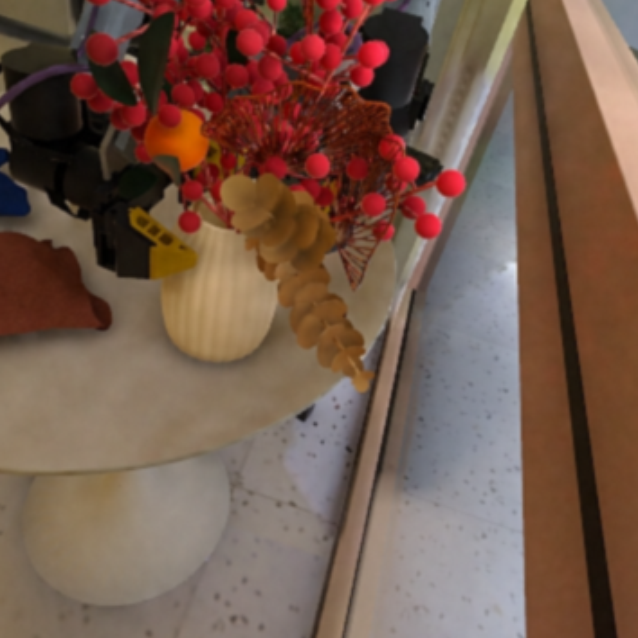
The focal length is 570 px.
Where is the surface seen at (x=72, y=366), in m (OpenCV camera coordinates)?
(-0.225, 0.043, 0.523)

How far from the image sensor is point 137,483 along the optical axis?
1092 millimetres

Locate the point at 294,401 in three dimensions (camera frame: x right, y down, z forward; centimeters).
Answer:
(-2.3, 7.7, 54.5)

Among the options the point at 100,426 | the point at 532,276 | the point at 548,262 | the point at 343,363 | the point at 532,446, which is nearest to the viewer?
the point at 343,363

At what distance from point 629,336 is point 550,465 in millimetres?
88

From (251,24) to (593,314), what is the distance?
246mm

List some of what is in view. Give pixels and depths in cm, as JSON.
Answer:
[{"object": "brown cloth", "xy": [45, 294], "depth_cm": 53.8}]

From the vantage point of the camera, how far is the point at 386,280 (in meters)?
0.70

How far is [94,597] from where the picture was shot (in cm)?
105.8

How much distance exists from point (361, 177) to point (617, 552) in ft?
0.70

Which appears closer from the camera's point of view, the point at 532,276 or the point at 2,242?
the point at 532,276

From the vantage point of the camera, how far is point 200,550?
3.764ft

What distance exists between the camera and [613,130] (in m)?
0.38

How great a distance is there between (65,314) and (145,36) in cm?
35.9

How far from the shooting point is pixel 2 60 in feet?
1.44

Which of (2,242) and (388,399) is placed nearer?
(2,242)

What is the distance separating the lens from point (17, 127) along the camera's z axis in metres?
0.47

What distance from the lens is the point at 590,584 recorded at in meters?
0.24
